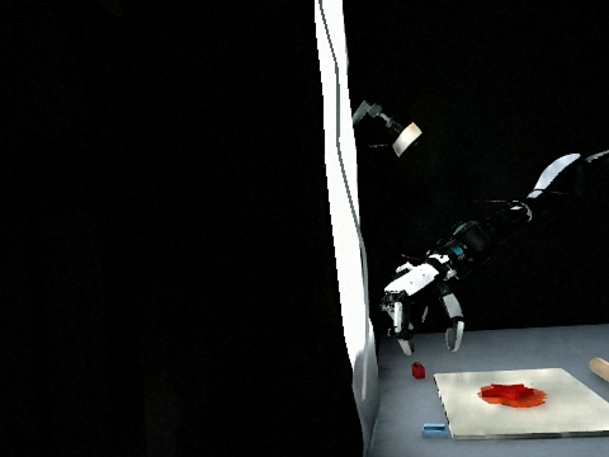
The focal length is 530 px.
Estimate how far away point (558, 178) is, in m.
1.094
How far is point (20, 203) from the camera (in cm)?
84.1
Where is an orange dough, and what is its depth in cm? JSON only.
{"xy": [522, 404], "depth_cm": 73.3}
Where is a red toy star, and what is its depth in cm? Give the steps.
Pixel: (494, 390)
Edge pixels: (482, 393), (533, 391)
Span in the image = sqrt((533 - 482)^2 + (393 - 391)^2) = 51 px
Physical span: about 7.4 cm
Depth = focal length * physical span / span in the image = 530 * 7.4 / 51 = 76.9 cm
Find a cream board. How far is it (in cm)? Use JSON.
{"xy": [562, 417], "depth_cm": 68.4}
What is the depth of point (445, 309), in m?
0.944
